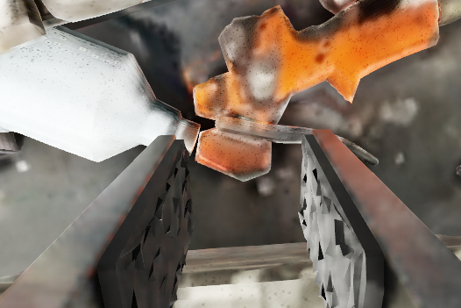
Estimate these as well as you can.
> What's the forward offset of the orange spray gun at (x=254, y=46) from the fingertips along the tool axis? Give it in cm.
12.0 cm
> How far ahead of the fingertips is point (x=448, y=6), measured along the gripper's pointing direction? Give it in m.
0.137 m
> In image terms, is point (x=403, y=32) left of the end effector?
No
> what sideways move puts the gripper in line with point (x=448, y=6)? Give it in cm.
Right: 10.3 cm
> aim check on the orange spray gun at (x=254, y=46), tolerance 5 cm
Yes
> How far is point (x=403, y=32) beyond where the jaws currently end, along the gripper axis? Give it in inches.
5.0 in
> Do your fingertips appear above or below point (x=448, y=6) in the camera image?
Below
